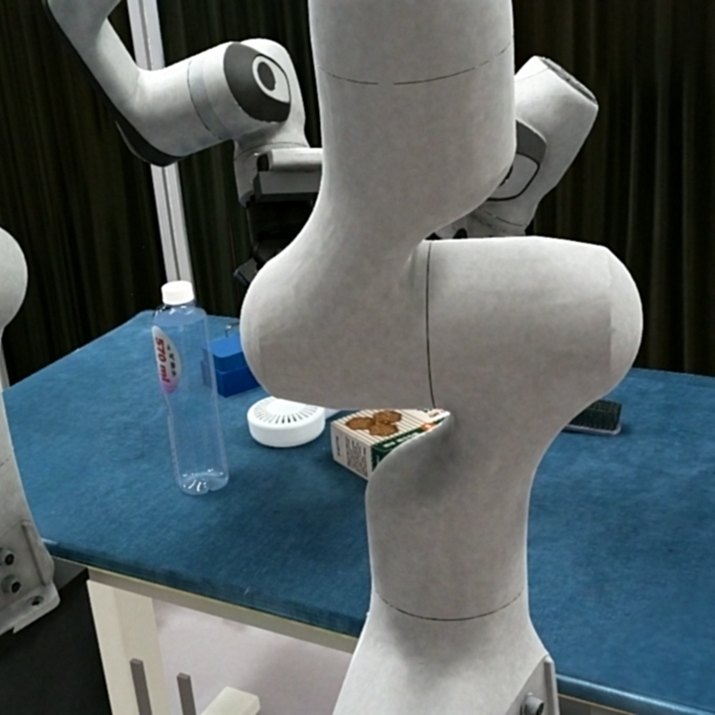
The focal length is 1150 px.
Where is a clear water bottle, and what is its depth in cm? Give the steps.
Location: (194, 439)
Edges: (177, 303), (204, 493)
Apparent size = sqrt((204 - 177)**2 + (493 - 303)**2) = 192 px
True size ~ 21.7 cm
Depth = focal length * true size / apparent size = 1150 * 21.7 / 192 = 130.0 cm
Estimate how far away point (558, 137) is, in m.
0.994
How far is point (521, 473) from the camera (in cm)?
74.3
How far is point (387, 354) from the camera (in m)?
0.707
